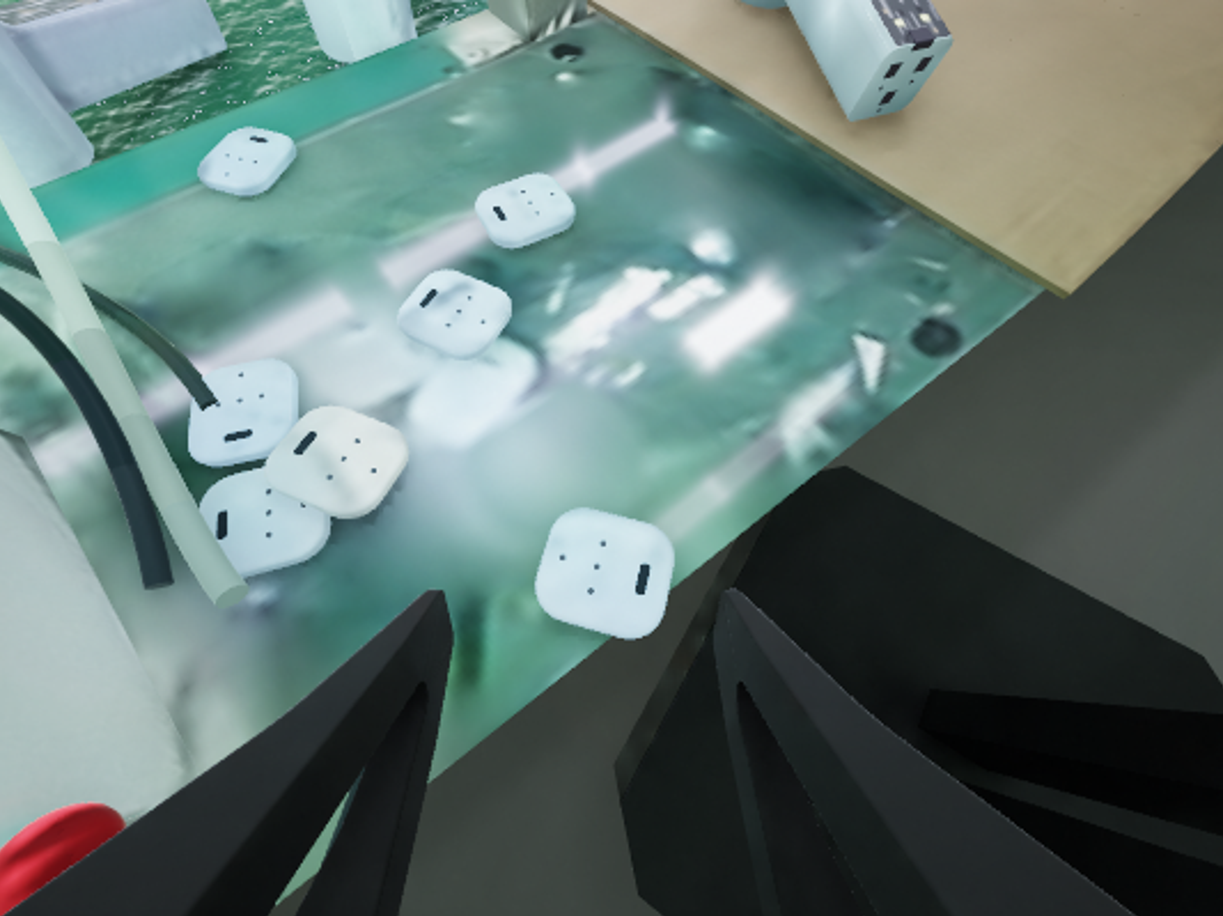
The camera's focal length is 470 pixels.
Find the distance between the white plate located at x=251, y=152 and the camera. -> About 0.201 m.
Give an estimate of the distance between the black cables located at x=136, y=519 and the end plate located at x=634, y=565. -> About 0.137 m.
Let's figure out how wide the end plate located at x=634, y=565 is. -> About 0.036 m.
